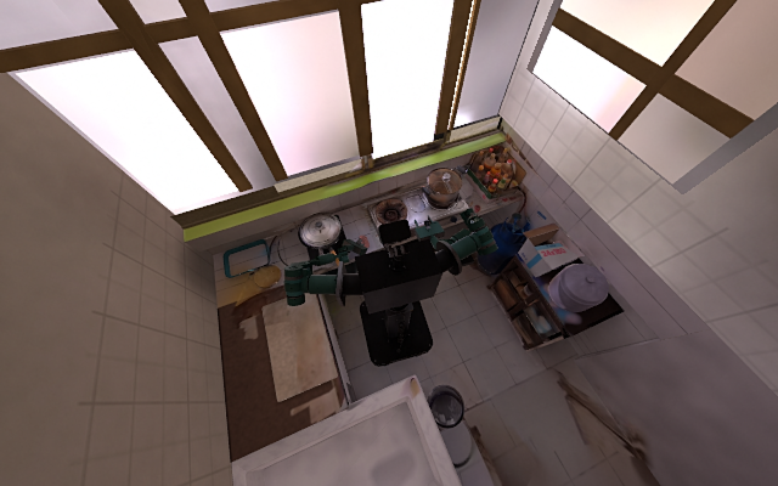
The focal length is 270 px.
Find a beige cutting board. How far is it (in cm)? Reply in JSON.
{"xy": [297, 348], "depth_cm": 163.0}
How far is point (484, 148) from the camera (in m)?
2.094
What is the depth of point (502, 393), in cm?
211.3
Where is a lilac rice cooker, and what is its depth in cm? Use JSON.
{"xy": [585, 281], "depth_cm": 158.6}
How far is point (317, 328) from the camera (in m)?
1.686
